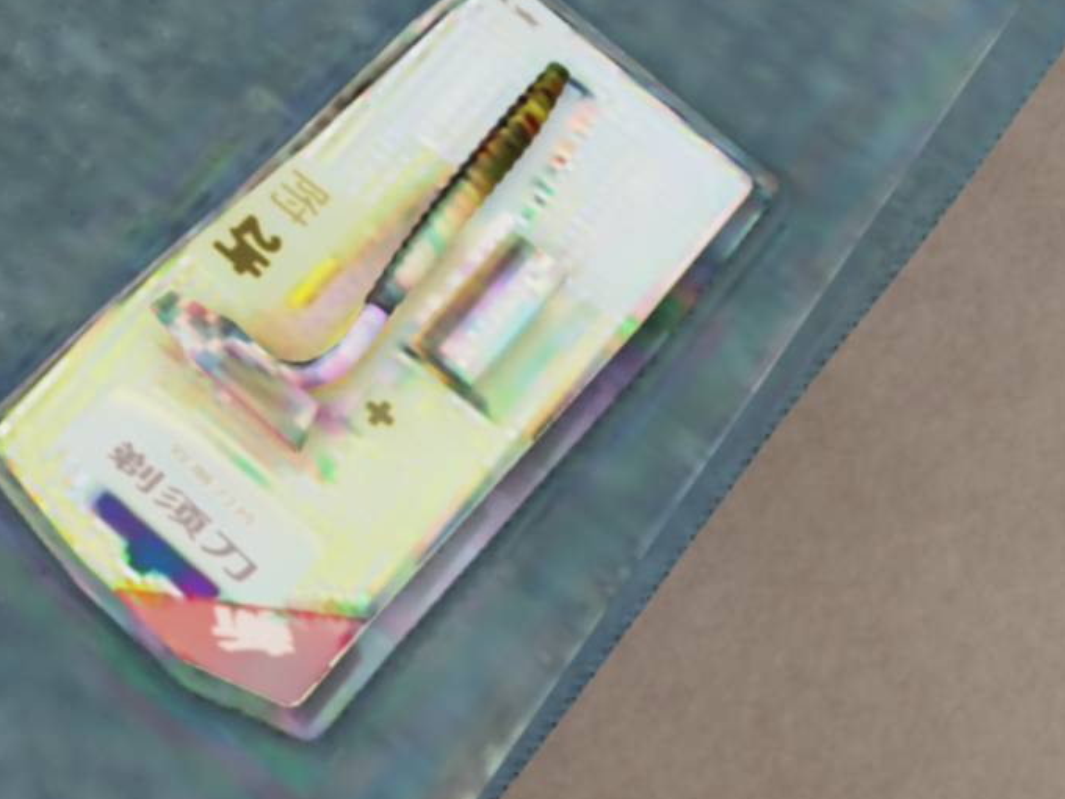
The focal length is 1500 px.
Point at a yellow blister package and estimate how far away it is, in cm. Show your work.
Pixel: (378, 453)
Edge pixels: (114, 620), (615, 45)
Size in pixels = √((615 − 114)² + (620 − 45)²) = 763 px
Actual size ≈ 19.7 cm
Distance = focal length × actual size ÷ size in pixels = 1500 × 19.7 ÷ 763 = 38.7 cm
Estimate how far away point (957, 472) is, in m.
1.199
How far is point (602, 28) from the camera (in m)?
0.414
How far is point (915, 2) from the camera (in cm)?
43.1
